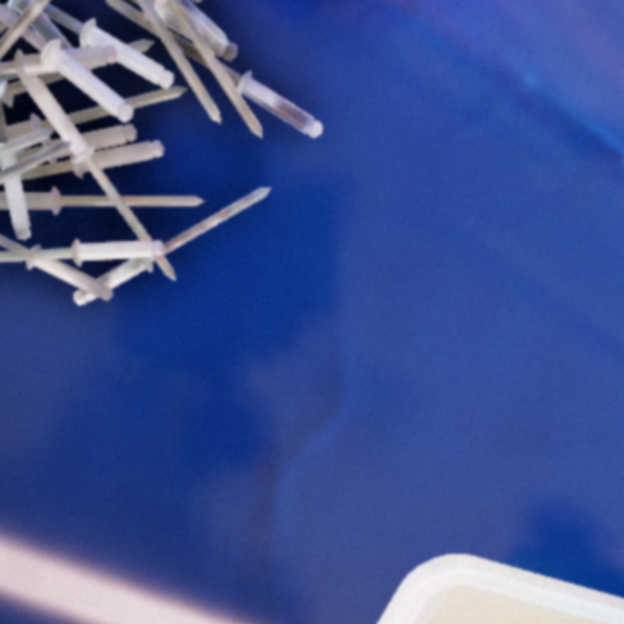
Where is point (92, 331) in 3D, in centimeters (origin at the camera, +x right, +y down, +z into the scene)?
(-4.8, 0.4, 16.8)

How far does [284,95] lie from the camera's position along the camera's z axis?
0.524ft

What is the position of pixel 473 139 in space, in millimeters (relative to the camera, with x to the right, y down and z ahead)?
(32, -34, 166)

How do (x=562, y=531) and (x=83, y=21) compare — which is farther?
(x=562, y=531)

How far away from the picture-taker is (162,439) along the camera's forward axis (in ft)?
0.580

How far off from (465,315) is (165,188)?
0.070 meters

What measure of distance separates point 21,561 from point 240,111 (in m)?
0.117

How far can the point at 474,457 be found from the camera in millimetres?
186

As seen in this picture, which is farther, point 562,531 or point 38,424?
point 562,531

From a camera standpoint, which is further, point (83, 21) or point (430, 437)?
point (430, 437)

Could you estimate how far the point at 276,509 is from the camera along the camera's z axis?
18.5cm

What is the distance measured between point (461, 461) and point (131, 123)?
4.16 inches

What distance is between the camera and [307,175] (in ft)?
0.539

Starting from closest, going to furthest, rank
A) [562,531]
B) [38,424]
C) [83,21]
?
[83,21]
[38,424]
[562,531]

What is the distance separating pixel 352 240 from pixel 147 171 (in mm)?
44

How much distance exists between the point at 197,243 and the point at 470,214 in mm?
57

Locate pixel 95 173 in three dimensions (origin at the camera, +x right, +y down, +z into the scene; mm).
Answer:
(-42, -26, 154)

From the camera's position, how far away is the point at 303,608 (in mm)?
194

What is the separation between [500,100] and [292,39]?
0.141 ft

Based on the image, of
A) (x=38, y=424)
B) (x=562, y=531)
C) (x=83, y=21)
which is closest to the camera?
(x=83, y=21)

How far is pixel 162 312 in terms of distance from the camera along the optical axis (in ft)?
0.554

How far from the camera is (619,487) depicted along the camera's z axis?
0.192 metres

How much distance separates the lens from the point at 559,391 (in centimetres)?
18.3
